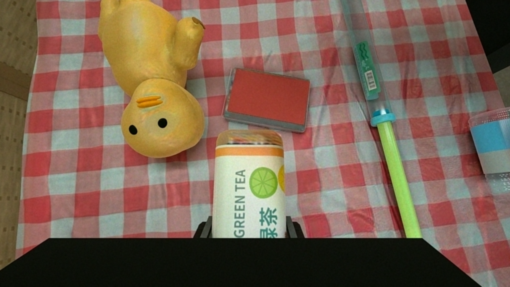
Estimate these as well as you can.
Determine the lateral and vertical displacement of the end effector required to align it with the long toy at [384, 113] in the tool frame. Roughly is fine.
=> right by 0.18 meters, up by 0.09 meters
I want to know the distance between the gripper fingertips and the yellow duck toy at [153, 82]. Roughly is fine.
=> roughly 0.18 meters
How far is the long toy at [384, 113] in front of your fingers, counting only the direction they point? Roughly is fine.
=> roughly 0.14 meters
